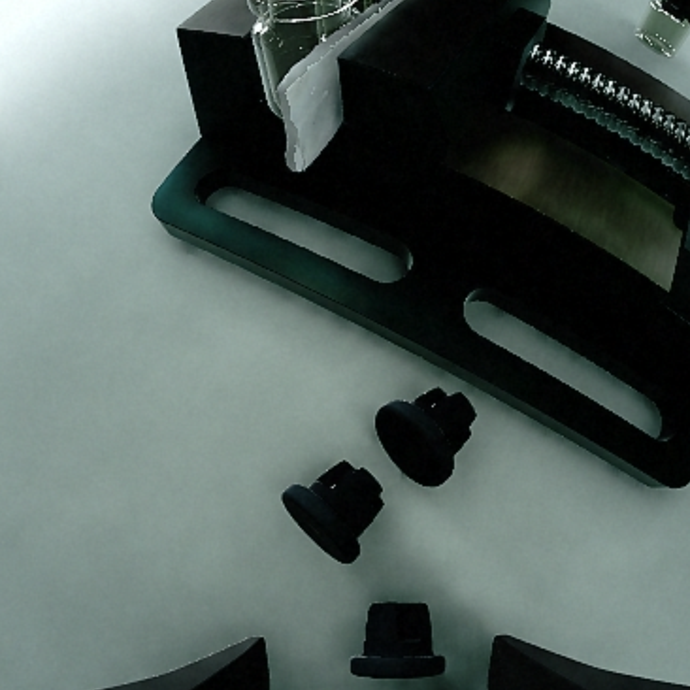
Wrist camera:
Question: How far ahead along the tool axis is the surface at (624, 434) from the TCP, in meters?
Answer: 0.009 m

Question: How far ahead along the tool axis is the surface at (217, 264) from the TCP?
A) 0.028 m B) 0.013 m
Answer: A

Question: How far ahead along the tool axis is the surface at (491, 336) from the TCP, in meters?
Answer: 0.023 m

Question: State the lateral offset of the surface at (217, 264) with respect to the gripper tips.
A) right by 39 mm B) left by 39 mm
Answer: B

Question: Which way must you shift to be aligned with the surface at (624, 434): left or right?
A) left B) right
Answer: B

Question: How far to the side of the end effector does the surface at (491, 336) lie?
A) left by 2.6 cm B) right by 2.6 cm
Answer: B

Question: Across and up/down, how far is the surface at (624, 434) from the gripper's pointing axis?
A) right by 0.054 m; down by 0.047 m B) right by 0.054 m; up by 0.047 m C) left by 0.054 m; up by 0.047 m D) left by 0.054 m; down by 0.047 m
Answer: B

